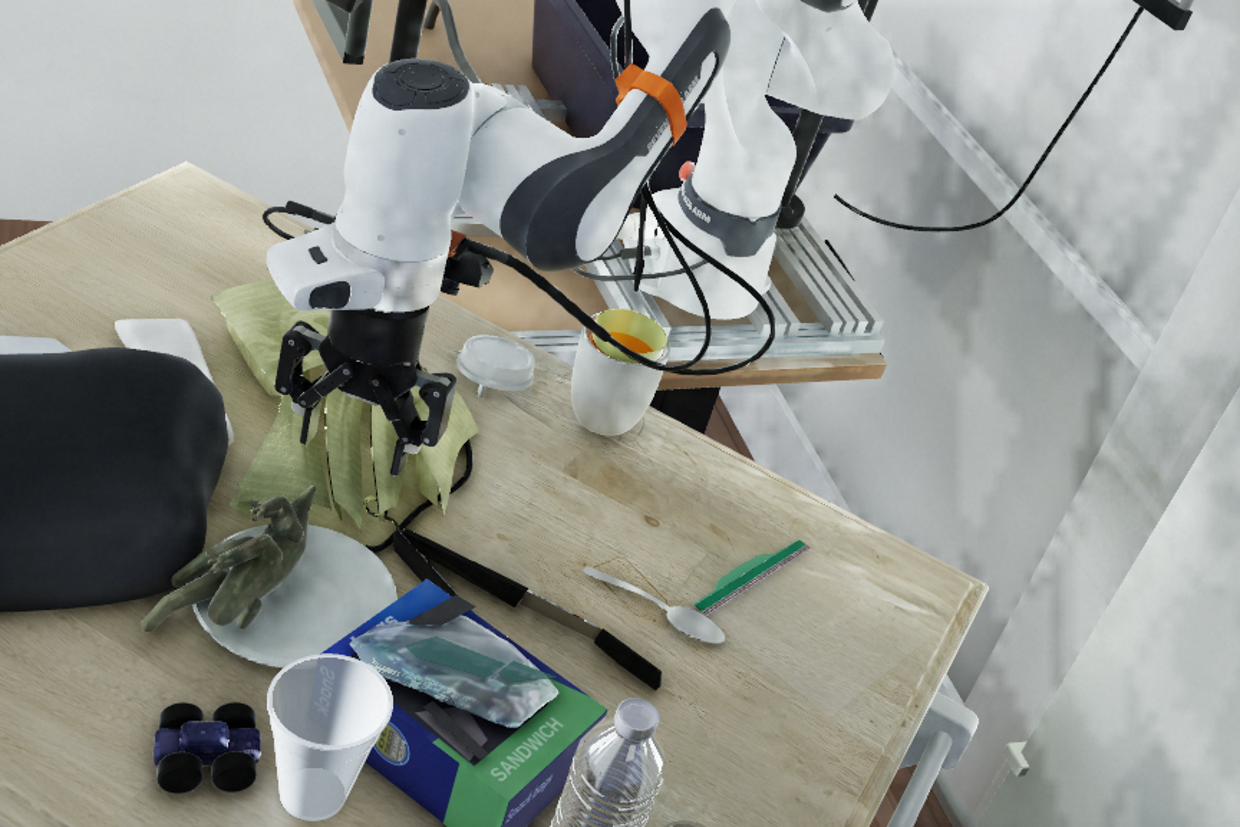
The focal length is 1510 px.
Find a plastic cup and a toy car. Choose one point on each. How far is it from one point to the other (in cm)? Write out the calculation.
Plastic cup: at (332, 711), depth ≈ 113.8 cm
Toy car: at (181, 767), depth ≈ 109.6 cm
Offset across the image ≈ 10.4 cm
Depth offset = 113.8 - 109.6 = 4.2 cm
Straight-line distance = sqrt(offset across the image^2 + depth offset^2) = sqrt(10.4^2 + 4.2^2) = 11.2 cm
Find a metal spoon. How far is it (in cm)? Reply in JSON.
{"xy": [683, 623], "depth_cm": 139.9}
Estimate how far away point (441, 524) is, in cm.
141.7
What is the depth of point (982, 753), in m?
2.463
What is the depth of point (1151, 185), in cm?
212.1
